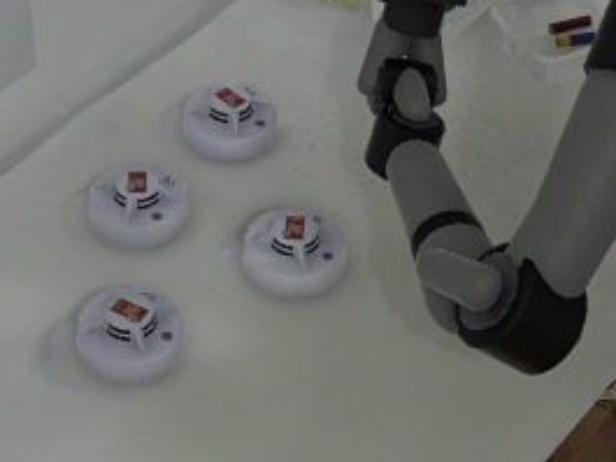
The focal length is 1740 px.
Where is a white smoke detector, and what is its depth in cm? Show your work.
Position in the image: (291, 256)
Edges: (244, 251), (343, 251)
Size in pixels = 343 − 244 = 99 px
Actual size ≈ 9.2 cm
Distance = focal length × actual size ÷ size in pixels = 1740 × 9.2 ÷ 99 = 161.7 cm
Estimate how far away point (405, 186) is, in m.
1.508
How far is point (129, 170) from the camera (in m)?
1.699
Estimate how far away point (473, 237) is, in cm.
142.0
